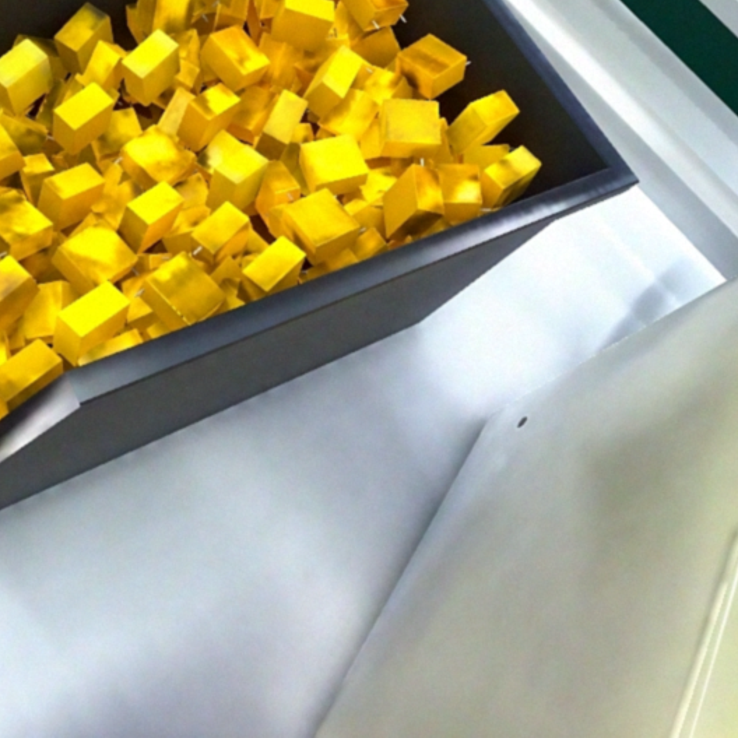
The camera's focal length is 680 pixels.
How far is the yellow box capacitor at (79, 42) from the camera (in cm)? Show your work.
True size ≈ 2.2 cm
Edges: (61, 61), (108, 15)
Size in the image = sqrt((108 - 61)^2 + (61 - 15)^2) = 66 px
Distance = focal length * true size / size in the image = 680 * 2.2 / 66 = 22.7 cm
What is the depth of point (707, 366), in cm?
16.4
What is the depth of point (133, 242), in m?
0.203
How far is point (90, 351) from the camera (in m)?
0.179
